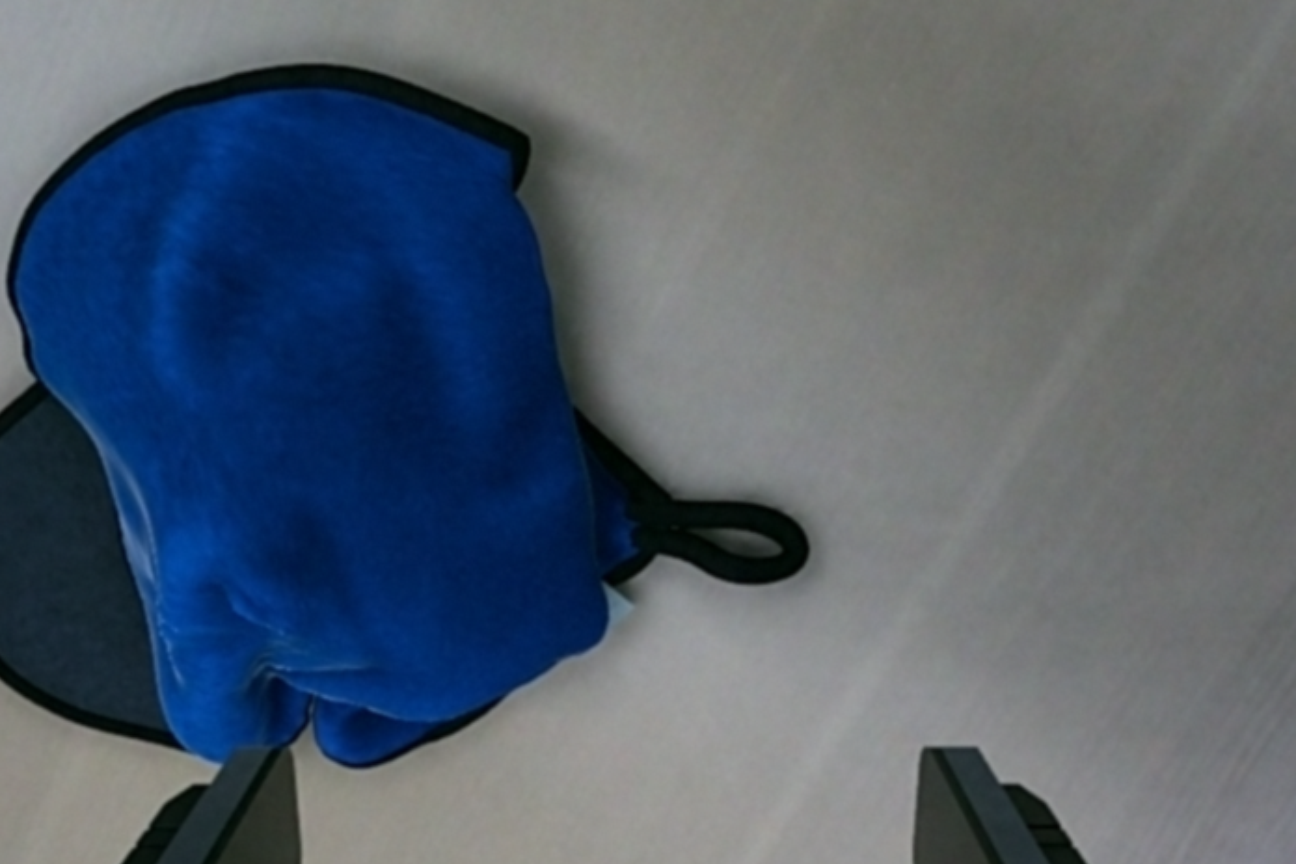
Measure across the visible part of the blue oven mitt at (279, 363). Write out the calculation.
Actual size: about 16.1 cm
Edges: (156, 98), (453, 735)
Size in pixels = sqrt((453 - 156)^2 + (735 - 98)^2) = 703 px
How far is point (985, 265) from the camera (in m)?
0.301
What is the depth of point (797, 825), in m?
0.344
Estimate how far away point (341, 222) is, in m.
0.265
